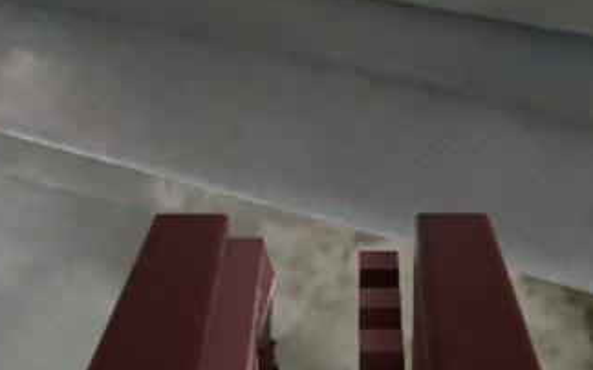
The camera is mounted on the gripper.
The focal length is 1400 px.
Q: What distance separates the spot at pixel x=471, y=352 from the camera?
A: I'd say 6.0 centimetres.
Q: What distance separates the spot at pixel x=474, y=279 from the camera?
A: I'd say 6.6 centimetres.
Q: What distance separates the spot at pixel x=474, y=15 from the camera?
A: I'd say 40.7 centimetres.
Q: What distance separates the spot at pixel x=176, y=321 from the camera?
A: I'd say 6.3 centimetres.
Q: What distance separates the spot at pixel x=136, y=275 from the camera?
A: I'd say 6.8 centimetres.
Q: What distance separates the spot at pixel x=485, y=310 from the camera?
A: I'd say 6.4 centimetres.
